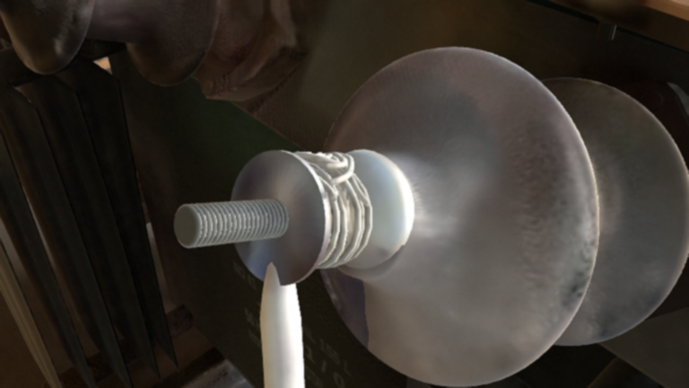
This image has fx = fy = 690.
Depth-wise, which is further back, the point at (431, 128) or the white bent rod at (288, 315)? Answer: When the point at (431, 128) and the white bent rod at (288, 315) are compared by camera distance, the farther is the point at (431, 128).
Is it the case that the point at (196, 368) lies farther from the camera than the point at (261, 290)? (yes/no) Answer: yes
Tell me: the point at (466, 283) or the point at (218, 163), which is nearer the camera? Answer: Comparing how far the point at (466, 283) and the point at (218, 163) are from the camera, the nearer is the point at (466, 283).
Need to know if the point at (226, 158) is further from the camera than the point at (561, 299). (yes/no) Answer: yes
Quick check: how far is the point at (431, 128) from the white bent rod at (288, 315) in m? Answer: The 3D distance between the point at (431, 128) and the white bent rod at (288, 315) comes to 0.089 meters.
